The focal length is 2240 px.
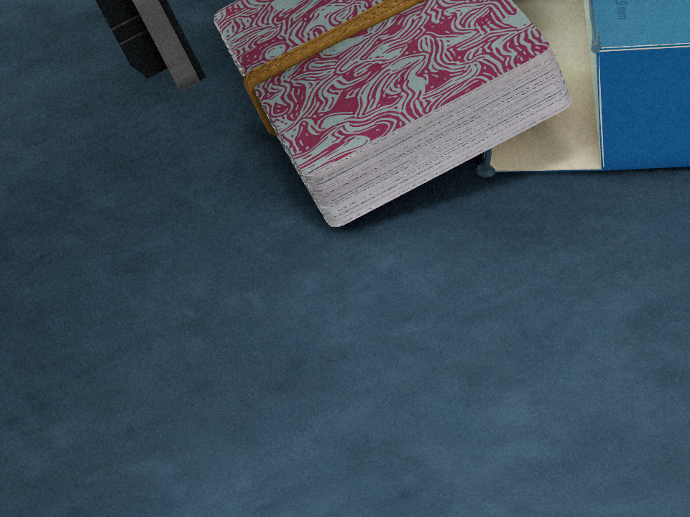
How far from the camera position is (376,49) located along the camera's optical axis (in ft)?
1.619

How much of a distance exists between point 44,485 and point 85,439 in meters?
0.015

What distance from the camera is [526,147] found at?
495 millimetres

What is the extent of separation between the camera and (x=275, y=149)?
50.8 cm

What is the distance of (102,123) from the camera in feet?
1.725

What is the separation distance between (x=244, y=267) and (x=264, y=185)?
0.033 metres

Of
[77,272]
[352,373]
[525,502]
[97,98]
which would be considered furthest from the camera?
[97,98]

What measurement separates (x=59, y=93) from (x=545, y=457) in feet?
0.619

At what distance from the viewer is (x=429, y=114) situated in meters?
0.465

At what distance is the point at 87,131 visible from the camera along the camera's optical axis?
0.523 metres

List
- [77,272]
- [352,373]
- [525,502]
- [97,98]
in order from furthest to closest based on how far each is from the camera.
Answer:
[97,98]
[77,272]
[352,373]
[525,502]

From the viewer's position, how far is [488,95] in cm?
46.7

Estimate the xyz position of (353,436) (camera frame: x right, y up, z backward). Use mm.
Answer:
(2, -33, -414)

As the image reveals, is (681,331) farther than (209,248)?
No

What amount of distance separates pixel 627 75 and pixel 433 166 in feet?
0.147

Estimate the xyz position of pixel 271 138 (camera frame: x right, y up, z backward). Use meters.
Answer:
(-0.017, 0.028, -0.512)

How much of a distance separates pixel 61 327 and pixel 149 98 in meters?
0.096

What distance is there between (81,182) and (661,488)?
6.67 inches

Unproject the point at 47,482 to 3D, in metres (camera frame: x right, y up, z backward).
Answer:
(-0.055, -0.041, -0.411)

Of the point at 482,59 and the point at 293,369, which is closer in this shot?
the point at 293,369

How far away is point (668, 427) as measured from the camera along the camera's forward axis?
0.408 m

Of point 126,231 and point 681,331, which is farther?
point 126,231

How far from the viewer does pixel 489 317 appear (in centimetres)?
44.3
